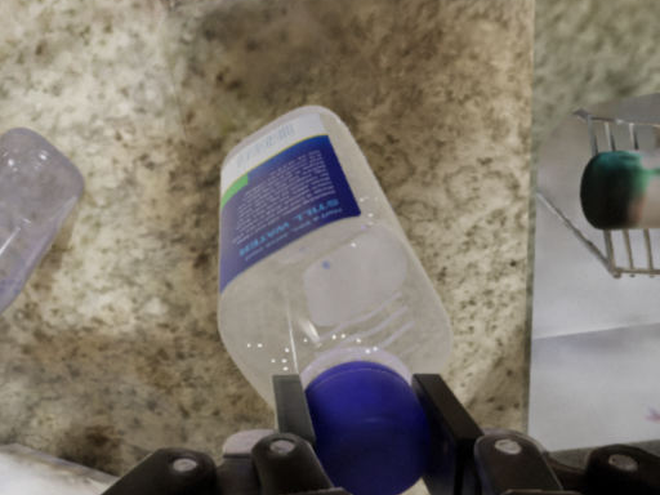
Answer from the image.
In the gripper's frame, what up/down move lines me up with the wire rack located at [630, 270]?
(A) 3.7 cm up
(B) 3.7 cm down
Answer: (B)
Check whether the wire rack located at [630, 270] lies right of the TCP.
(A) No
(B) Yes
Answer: (B)
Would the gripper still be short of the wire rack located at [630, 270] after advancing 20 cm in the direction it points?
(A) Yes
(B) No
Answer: (A)
